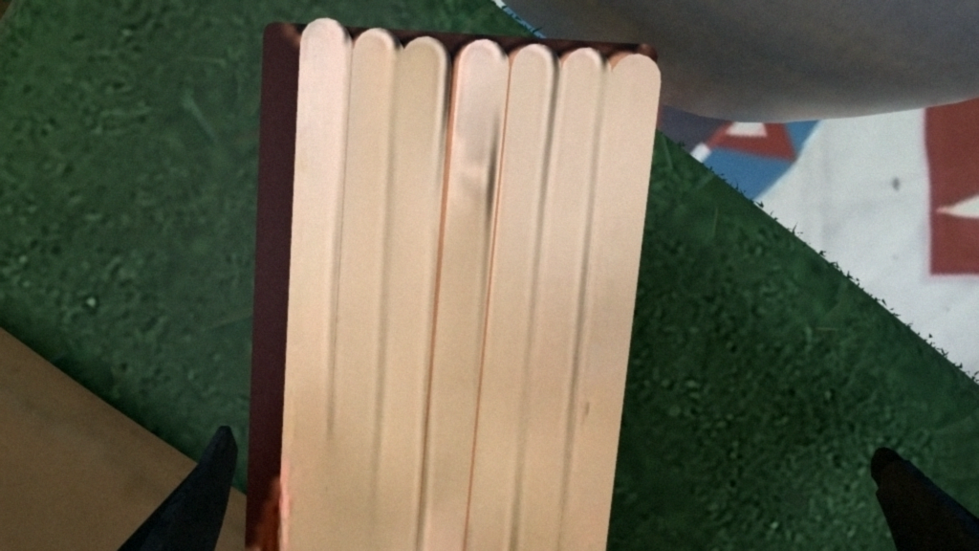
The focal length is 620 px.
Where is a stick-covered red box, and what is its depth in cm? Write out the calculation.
Position in the image: (530, 191)
Edge pixels: (254, 283), (635, 297)
Size in the image = sqrt((635 - 254)**2 + (297 - 283)**2) = 381 px
True size ~ 7.3 cm
Distance from the camera = focal length * true size / size in the image = 620 * 7.3 / 381 = 11.9 cm
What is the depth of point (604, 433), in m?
0.12
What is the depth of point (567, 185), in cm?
11.4
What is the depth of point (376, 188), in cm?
11.4
